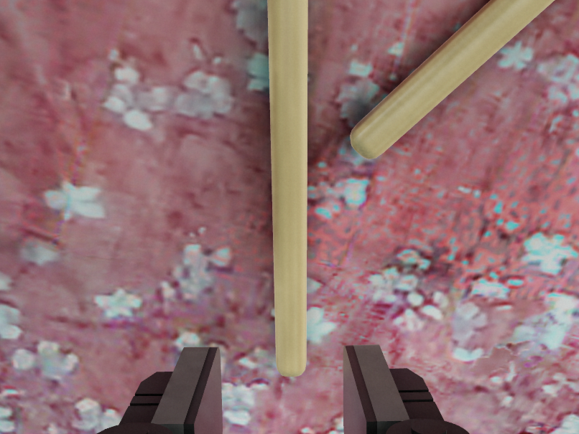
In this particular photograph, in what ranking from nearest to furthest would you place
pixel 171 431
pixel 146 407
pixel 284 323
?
pixel 171 431 → pixel 146 407 → pixel 284 323

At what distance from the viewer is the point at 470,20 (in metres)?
0.136

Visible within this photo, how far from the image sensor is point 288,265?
0.157 meters

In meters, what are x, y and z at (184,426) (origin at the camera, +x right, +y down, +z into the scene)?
(-0.016, 0.031, 0.117)

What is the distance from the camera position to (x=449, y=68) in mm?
136

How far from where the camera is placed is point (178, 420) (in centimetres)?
11.9

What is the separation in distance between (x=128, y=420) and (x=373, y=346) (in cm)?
4.8

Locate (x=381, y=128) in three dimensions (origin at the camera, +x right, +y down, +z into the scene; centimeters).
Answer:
(1.7, -1.6, 14.2)

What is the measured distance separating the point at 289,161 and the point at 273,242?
0.020 metres

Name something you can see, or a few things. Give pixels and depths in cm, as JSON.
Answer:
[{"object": "wooden chopstick", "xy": [292, 340], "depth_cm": 16.7}]

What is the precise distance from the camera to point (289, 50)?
0.134 metres

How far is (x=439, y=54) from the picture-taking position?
13.7 centimetres

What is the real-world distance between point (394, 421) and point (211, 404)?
0.121 ft

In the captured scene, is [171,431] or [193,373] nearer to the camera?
[171,431]

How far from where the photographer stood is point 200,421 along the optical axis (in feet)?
0.409

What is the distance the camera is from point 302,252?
15.6 cm

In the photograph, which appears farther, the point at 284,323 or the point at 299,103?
the point at 284,323
